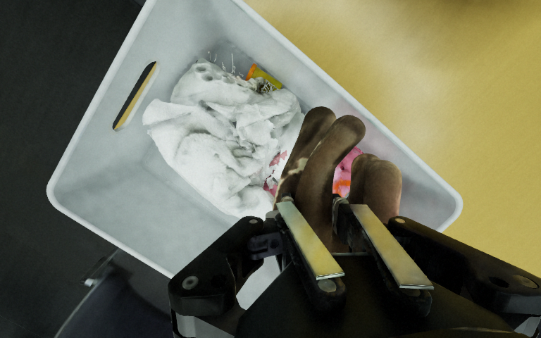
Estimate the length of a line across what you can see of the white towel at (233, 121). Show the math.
Actual span ≈ 17.8 cm
Edge pixels: (191, 186), (262, 77)
Span in pixels = sqrt((262 - 191)^2 + (186 - 77)^2) = 130 px
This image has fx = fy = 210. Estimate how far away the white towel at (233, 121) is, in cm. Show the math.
Depth = focal length * actual span / span in pixels = 210 * 17.8 / 130 = 28.8 cm
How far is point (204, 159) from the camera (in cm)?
28.0
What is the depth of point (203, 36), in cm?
28.5
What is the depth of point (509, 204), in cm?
40.5
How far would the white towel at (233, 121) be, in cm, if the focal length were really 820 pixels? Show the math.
Depth = focal length * actual span / span in pixels = 820 * 17.8 / 130 = 112.3 cm
